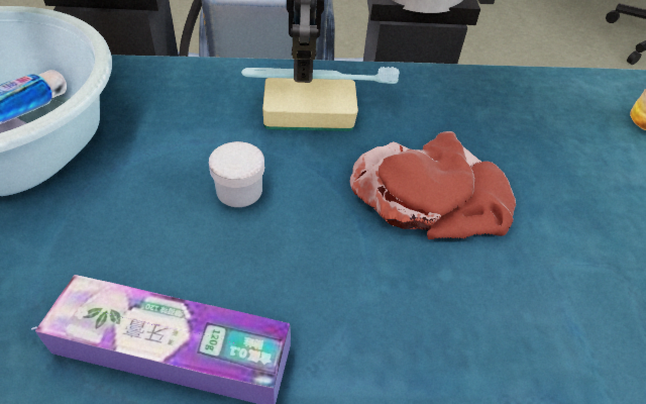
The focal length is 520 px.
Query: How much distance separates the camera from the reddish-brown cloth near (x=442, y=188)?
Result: about 526 mm
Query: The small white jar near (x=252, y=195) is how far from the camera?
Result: about 531 mm
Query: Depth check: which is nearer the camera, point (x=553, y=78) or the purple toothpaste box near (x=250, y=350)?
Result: the purple toothpaste box near (x=250, y=350)
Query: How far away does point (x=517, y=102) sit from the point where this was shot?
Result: about 690 mm
